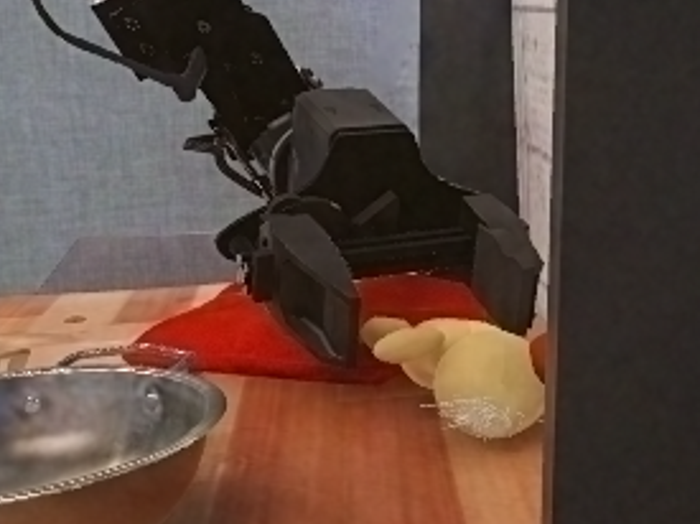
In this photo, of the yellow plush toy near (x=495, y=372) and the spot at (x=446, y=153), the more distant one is the spot at (x=446, y=153).
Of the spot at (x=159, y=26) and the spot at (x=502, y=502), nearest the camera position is the spot at (x=502, y=502).
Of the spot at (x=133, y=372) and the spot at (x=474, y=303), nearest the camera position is the spot at (x=133, y=372).
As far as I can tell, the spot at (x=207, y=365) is 0.431 m from the camera.
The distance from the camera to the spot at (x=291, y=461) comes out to 0.344 m.
